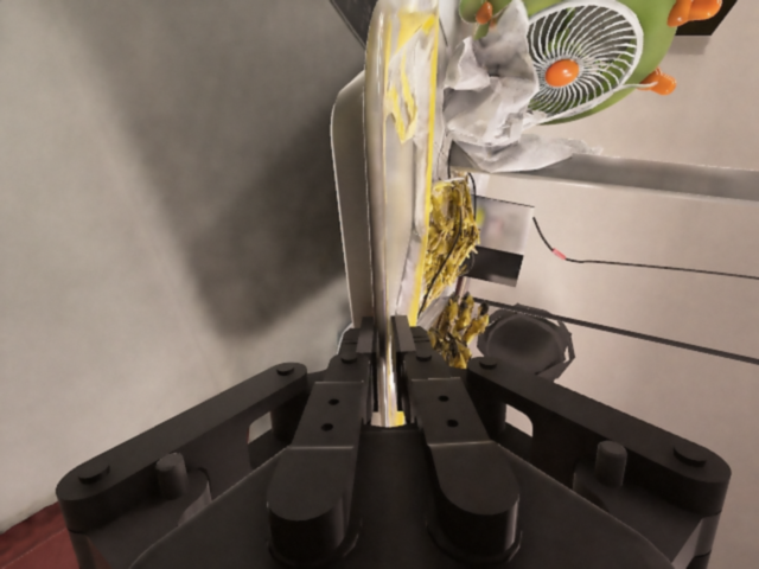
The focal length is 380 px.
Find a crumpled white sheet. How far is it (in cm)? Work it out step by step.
Location: (478, 107)
Edge pixels: (446, 136), (539, 86)
Size in pixels = √((539 - 446)² + (136 - 86)²) = 106 px
Real size ≈ 13.5 cm
Depth = focal length × real size / size in pixels = 380 × 13.5 / 106 = 48.4 cm
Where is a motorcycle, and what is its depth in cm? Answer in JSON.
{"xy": [453, 308], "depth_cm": 73.4}
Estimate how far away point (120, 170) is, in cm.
13.5
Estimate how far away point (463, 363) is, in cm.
62.8
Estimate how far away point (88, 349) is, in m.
0.138
